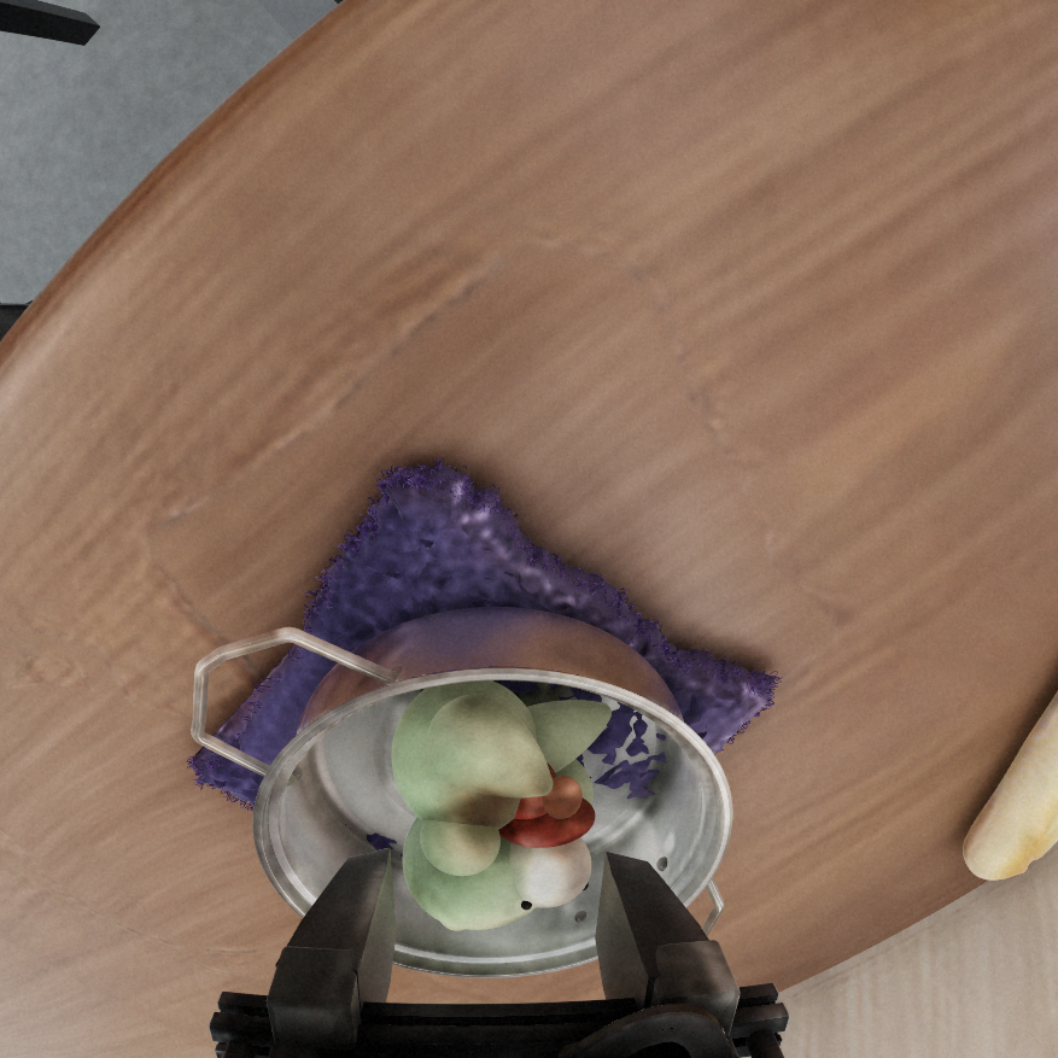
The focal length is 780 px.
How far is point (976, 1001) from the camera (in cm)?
21.3
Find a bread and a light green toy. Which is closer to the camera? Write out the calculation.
Bread: pixel (1004, 831), depth ≈ 20.0 cm
Light green toy: pixel (469, 763), depth ≈ 13.9 cm
Compare the depths: 13.9 < 20.0
Answer: light green toy
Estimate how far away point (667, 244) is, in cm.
13.5
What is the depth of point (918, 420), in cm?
15.2
